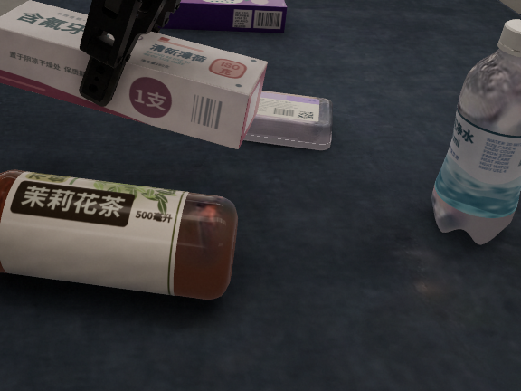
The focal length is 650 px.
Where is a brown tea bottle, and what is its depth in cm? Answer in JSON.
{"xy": [40, 231], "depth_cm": 39.2}
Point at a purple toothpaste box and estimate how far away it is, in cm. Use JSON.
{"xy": [221, 9], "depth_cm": 81.3}
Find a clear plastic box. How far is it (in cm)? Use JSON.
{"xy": [274, 116], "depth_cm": 59.2}
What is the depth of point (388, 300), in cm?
43.6
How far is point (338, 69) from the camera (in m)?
0.754
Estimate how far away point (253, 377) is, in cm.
37.4
